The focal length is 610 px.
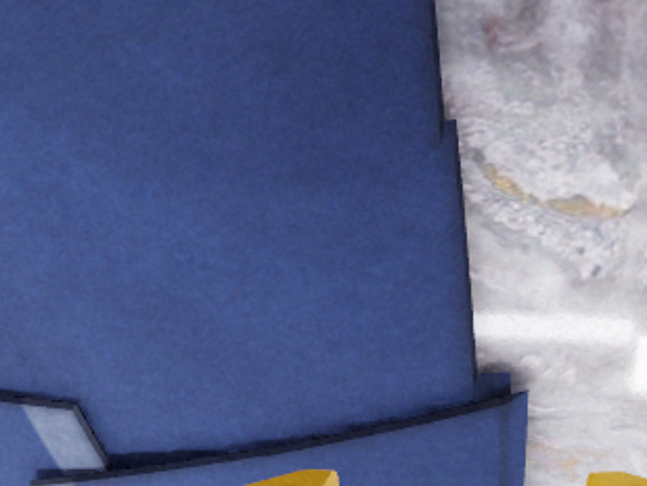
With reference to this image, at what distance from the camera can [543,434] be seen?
16.1 cm

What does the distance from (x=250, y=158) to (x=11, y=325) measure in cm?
10.3

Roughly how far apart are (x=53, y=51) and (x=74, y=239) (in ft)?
0.167

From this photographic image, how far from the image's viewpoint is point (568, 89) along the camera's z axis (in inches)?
4.94

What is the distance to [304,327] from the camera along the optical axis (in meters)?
0.157

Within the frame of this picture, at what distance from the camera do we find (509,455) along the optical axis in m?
0.156

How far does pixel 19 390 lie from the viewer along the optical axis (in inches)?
7.49

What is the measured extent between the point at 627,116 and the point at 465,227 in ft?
0.150

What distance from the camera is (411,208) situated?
13.9 cm

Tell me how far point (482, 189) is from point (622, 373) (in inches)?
2.58

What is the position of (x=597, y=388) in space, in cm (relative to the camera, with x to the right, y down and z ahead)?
(7.5, 4.0, 15.2)

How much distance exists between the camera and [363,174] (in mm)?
138

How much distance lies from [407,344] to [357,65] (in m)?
0.070

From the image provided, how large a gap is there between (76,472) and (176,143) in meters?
0.126

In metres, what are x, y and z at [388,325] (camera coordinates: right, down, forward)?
(0.016, 0.021, 0.152)

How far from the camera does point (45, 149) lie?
15.2 cm

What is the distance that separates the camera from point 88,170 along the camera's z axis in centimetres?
15.2

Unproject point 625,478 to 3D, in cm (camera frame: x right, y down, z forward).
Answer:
(4.4, 3.5, 7.8)
